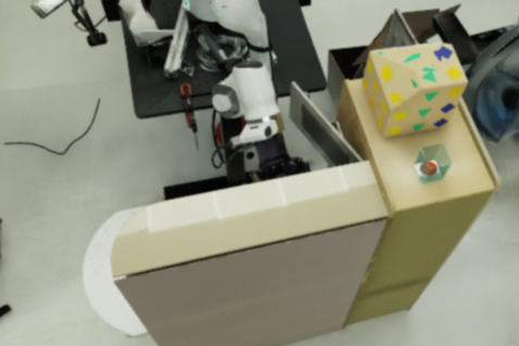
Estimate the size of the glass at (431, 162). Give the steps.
Physical size ~ 9.0 cm
Endpoints: (415, 167), (451, 158)
Size in pixels = sqrt((451 - 415)**2 + (167 - 158)**2) = 37 px
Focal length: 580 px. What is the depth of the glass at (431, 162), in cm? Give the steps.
Depth = focal length * physical size / size in pixels = 580 * 9.0 / 37 = 141.1 cm
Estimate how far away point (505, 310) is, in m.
2.330
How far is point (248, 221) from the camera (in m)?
1.309
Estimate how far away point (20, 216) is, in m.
2.292
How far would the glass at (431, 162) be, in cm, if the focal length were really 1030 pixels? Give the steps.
Depth = focal length * physical size / size in pixels = 1030 * 9.0 / 37 = 250.5 cm
